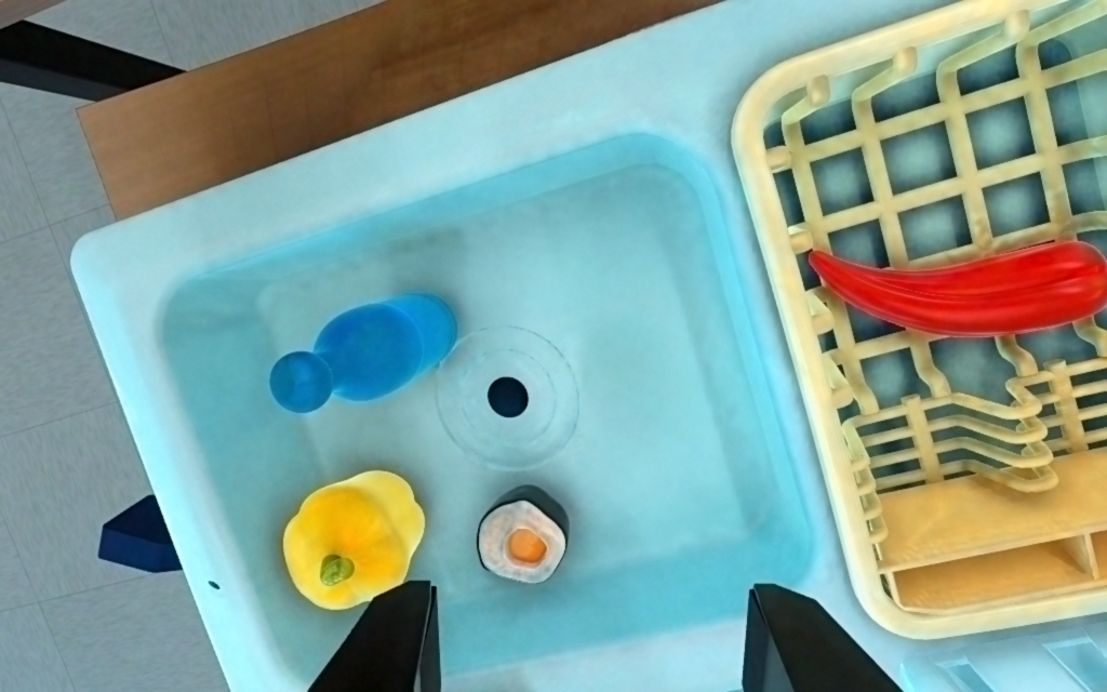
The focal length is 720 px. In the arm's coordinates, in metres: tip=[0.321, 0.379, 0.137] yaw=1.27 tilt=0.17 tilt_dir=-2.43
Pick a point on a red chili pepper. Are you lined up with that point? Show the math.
Red chili pepper: at (1078, 290)
Going straight down, the gripper lands at: (629, 406)
Error right in the picture ~ 0.140 m
Error up in the picture ~ 0.054 m
Picture right, in the arm's axes = (cos(yaw), sin(yaw)) = (cos(1.27), sin(1.27)) = (0.296, 0.955)
Picture up, in the arm's axes = (-sin(yaw), cos(yaw)) = (-0.955, 0.296)
Move = error right * picture right + error up * picture up = 0.140 * (0.296, 0.955) + 0.054 * (-0.955, 0.296) = (-0.010, 0.150) m
Target = tip + move = (0.321, 0.379) + (-0.010, 0.150) = (0.311, 0.529) m
Distance to move = sqrt((-0.010)**2 + 0.150**2) = 0.150 m
Lined up (within 0.02 m)? 0.150 >= 0.02, so no
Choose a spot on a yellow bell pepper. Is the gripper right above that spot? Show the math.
Yellow bell pepper: at (339, 558)
Going straight down, the gripper lands at: (629, 406)
Error right in the picture ~ -0.102 m
Error up in the picture ~ -0.047 m
Picture right, in the arm's axes = (cos(yaw), sin(yaw)) = (cos(1.27), sin(1.27)) = (0.296, 0.955)
Picture up, in the arm's axes = (-sin(yaw), cos(yaw)) = (-0.955, 0.296)
Move = error right * picture right + error up * picture up = -0.102 * (0.296, 0.955) + (-0.047) * (-0.955, 0.296) = (0.015, -0.111) m
Target = tip + move = (0.321, 0.379) + (0.015, -0.111) = (0.336, 0.268) m
Distance to move = sqrt(0.015**2 + (-0.111)**2) = 0.112 m
Lined up (within 0.02 m)? 0.112 >= 0.02, so no
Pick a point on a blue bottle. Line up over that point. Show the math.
Blue bottle: at (404, 344)
Going straight down, the gripper lands at: (629, 406)
Error right in the picture ~ -0.071 m
Error up in the picture ~ 0.034 m
Picture right, in the arm's axes = (cos(yaw), sin(yaw)) = (cos(1.27), sin(1.27)) = (0.296, 0.955)
Picture up, in the arm's axes = (-sin(yaw), cos(yaw)) = (-0.955, 0.296)
Move = error right * picture right + error up * picture up = -0.071 * (0.296, 0.955) + 0.034 * (-0.955, 0.296) = (-0.053, -0.058) m
Target = tip + move = (0.321, 0.379) + (-0.053, -0.058) = (0.268, 0.321) m
Distance to move = sqrt((-0.053)**2 + (-0.058)**2) = 0.079 m
Lined up to begin with (within 0.02 m)? 0.079 >= 0.02, so no
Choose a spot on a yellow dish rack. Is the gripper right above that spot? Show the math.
Yellow dish rack: at (1037, 568)
Going straight down, the gripper lands at: (629, 406)
Error right in the picture ~ 0.132 m
Error up in the picture ~ -0.033 m
Picture right, in the arm's axes = (cos(yaw), sin(yaw)) = (cos(1.27), sin(1.27)) = (0.296, 0.955)
Picture up, in the arm's axes = (-sin(yaw), cos(yaw)) = (-0.955, 0.296)
Move = error right * picture right + error up * picture up = 0.132 * (0.296, 0.955) + (-0.033) * (-0.955, 0.296) = (0.071, 0.116) m
Target = tip + move = (0.321, 0.379) + (0.071, 0.116) = (0.392, 0.495) m
Distance to move = sqrt(0.071**2 + 0.116**2) = 0.136 m
Lined up (within 0.02 m)? 0.136 >= 0.02, so no
